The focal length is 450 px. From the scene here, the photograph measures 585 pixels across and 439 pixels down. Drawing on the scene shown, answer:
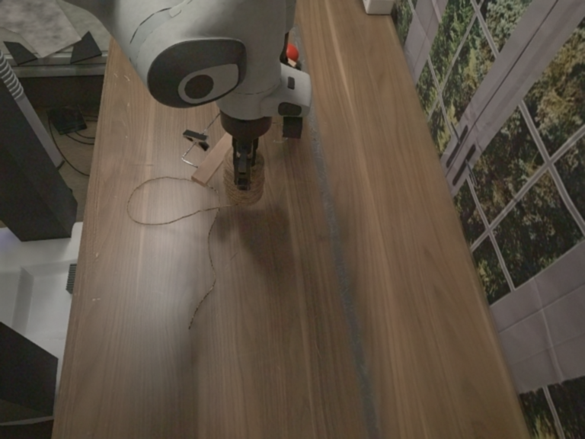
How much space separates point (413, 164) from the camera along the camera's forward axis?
0.96 m

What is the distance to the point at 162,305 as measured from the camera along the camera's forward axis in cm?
75.9

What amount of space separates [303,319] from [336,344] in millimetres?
69

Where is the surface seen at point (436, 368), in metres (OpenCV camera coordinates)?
(0.242, 0.250, 0.747)

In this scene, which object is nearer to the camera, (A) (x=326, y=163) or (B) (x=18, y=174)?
(A) (x=326, y=163)

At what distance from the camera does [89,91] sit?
200.7 cm

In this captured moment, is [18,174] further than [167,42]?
Yes

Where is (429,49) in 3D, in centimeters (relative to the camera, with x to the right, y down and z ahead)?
(31.1, -38.5, 100.6)

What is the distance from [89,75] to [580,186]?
1.94m

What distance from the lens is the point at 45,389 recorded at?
1.08 metres

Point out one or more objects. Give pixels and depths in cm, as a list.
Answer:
- wooden bar (206, 173): 75.7 cm
- power brick (62, 116): 197.6 cm

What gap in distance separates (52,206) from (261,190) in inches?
29.54

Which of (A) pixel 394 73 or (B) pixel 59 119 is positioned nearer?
(A) pixel 394 73

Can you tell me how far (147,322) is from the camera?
74.2 centimetres

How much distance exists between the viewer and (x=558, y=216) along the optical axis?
61.8cm

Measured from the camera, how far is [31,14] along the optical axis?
1912 millimetres

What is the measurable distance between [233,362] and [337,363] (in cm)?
17.0

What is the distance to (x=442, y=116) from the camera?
3.116ft
